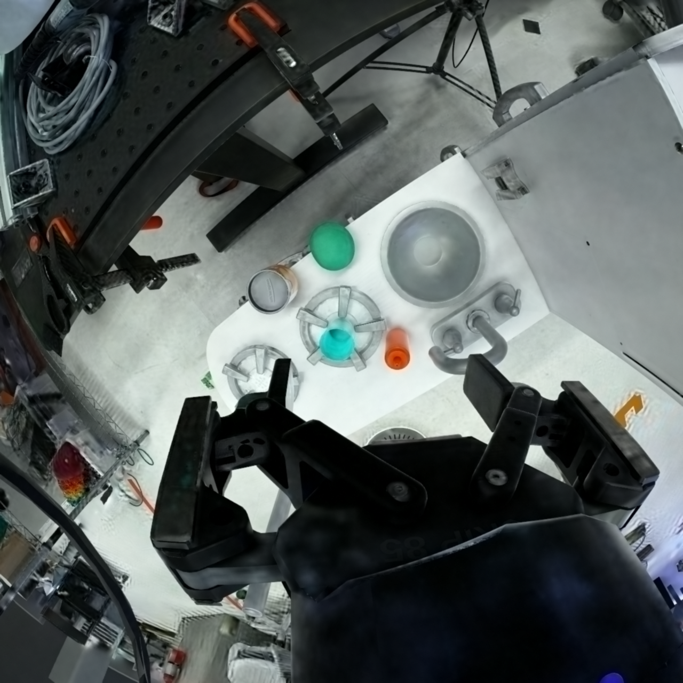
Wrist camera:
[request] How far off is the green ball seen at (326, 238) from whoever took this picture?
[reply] About 17.2 in.
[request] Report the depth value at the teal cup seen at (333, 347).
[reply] About 20.0 in.
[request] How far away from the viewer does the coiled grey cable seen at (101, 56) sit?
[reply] About 6.5 in.
